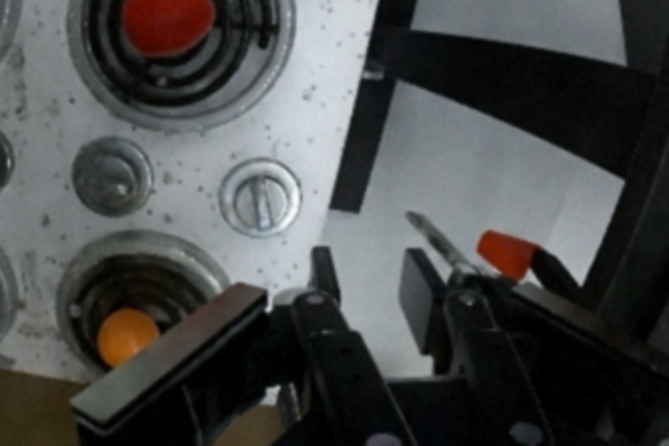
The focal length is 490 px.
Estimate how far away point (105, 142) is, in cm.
28.3
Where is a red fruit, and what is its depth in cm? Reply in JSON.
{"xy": [188, 17], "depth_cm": 21.5}
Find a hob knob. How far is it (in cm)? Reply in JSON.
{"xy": [252, 200], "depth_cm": 30.0}
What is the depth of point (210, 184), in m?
0.31
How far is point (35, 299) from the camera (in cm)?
32.9
